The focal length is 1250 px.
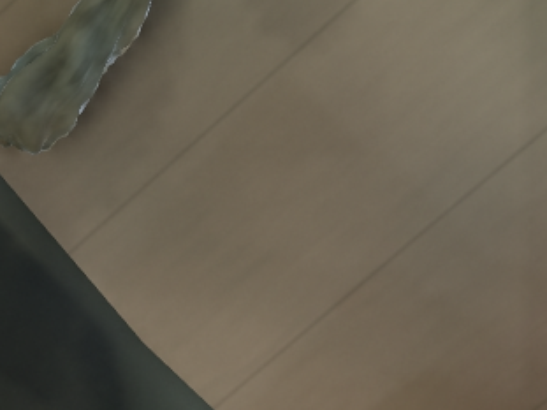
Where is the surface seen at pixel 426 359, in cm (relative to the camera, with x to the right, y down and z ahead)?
(7.5, 7.6, 61.3)

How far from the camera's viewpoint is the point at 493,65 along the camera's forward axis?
1.923 feet

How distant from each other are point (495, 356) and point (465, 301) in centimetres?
3.2

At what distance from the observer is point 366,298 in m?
0.61

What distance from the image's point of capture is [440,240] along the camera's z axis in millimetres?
602

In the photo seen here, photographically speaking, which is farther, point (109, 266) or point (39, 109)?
point (109, 266)

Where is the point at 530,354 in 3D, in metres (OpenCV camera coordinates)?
(0.126, 0.074, 0.611)

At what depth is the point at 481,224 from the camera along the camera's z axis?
1.968 ft

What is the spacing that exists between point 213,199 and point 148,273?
0.160 feet

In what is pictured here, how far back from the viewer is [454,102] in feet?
1.93

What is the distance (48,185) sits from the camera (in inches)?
23.62

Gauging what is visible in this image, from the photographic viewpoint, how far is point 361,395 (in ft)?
2.02

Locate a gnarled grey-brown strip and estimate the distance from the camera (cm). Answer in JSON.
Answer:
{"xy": [67, 74], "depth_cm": 54.5}

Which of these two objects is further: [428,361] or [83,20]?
[428,361]

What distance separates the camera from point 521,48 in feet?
1.92

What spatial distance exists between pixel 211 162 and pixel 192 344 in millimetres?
91
